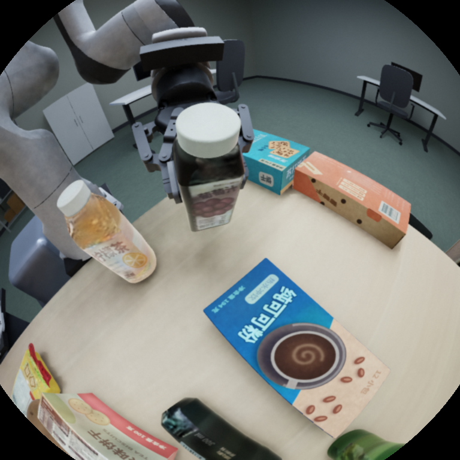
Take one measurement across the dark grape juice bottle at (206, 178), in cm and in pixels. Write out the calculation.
True span ≈ 5.2 cm
Edge pixels: (178, 185), (244, 170)
Span in pixels = √((244 − 178)² + (185 − 170)²) = 68 px
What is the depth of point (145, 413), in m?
0.146
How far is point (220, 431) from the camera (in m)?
0.109
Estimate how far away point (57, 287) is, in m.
0.398
